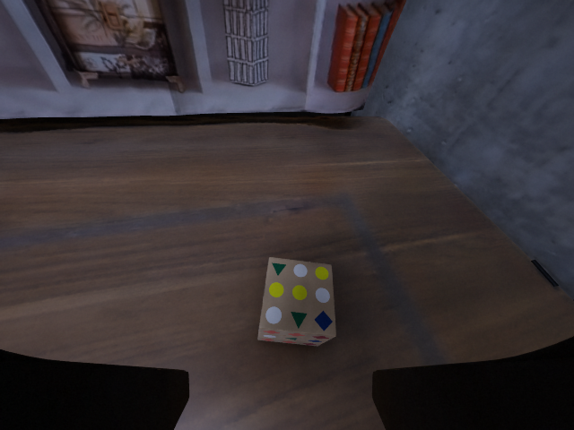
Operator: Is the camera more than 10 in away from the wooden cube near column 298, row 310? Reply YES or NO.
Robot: NO
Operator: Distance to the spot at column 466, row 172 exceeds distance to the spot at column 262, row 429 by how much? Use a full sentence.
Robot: The spot at column 466, row 172 is more remote from the camera than the spot at column 262, row 429 by 8.2 in.
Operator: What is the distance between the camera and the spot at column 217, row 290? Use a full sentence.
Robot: Looking through the camera, the spot at column 217, row 290 is about 8.4 in away.
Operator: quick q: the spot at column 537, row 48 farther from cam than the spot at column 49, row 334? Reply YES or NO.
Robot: YES
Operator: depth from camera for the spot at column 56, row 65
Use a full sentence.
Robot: The camera is separated from the spot at column 56, row 65 by 11.0 in.
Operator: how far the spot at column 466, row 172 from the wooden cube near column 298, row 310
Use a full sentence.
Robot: The wooden cube near column 298, row 310 lies at a distance from the spot at column 466, row 172 of about 15.5 in.
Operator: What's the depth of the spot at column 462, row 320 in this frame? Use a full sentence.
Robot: The spot at column 462, row 320 has a depth from the camera of 8.9 in.
